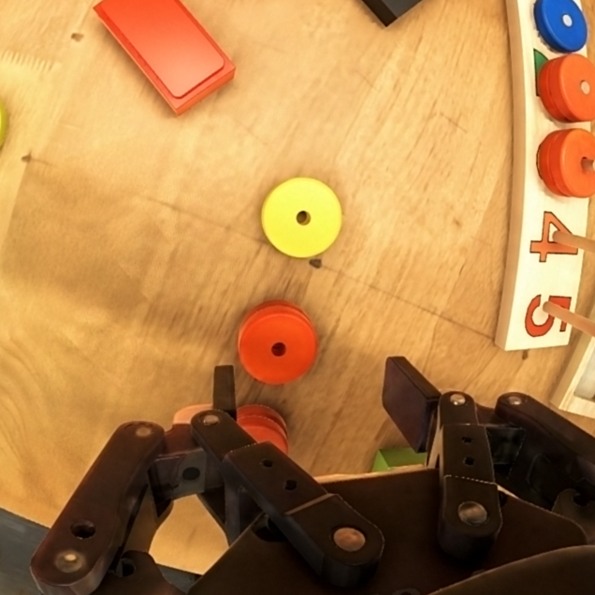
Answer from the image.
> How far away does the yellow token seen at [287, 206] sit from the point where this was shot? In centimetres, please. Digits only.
19.7
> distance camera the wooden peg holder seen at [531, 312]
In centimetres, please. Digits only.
23.4
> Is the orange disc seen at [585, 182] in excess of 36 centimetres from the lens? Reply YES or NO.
NO
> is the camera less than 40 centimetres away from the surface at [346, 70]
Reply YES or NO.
YES
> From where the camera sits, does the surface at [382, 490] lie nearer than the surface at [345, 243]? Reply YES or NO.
YES
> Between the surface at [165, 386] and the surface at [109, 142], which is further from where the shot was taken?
surface at [165, 386]
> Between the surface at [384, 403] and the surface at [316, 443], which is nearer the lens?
surface at [384, 403]
